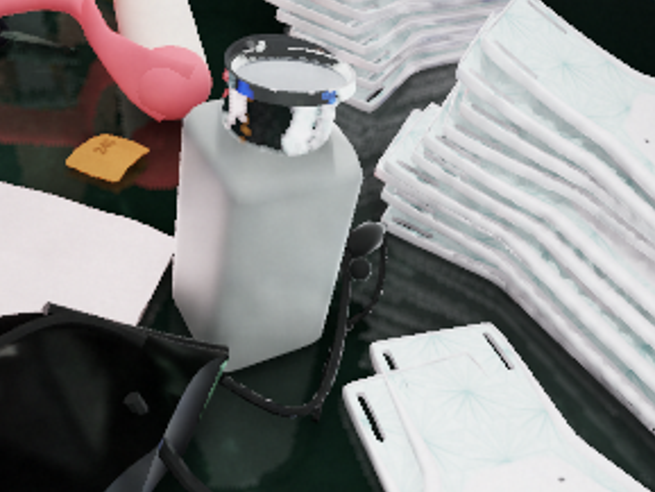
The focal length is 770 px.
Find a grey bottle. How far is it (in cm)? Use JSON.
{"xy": [261, 223], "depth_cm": 27.1}
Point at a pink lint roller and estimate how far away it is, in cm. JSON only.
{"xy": [157, 3], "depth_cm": 45.2}
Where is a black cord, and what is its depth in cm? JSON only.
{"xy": [361, 234], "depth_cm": 34.4}
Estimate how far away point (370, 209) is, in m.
0.428
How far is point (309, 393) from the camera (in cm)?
32.9
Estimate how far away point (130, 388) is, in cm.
23.1
